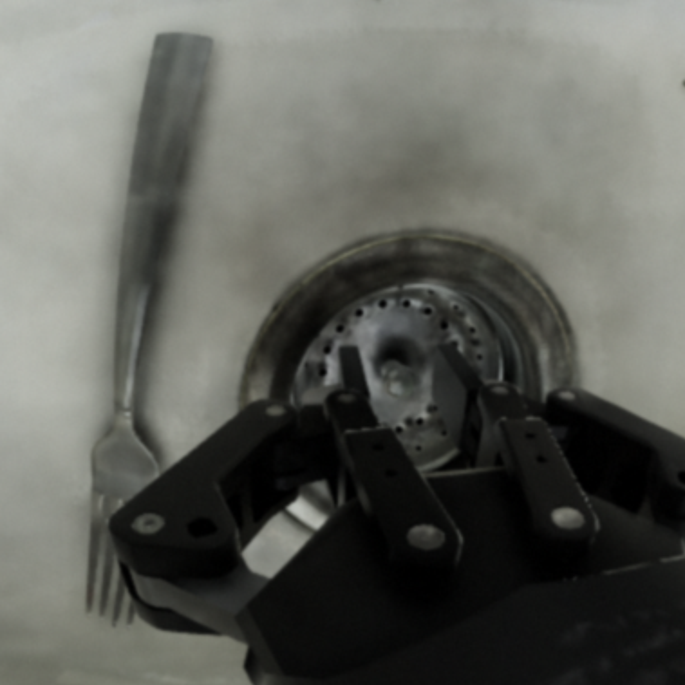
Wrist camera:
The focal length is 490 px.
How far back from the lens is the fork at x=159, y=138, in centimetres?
12.5 centimetres.
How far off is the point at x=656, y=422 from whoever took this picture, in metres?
0.167 metres.
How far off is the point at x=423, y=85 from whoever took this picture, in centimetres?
13.3 centimetres.
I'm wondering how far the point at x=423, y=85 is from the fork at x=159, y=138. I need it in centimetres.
8.2 centimetres.
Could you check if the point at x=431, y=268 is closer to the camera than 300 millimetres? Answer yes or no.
Yes.
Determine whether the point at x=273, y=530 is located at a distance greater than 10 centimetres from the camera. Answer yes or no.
Yes.
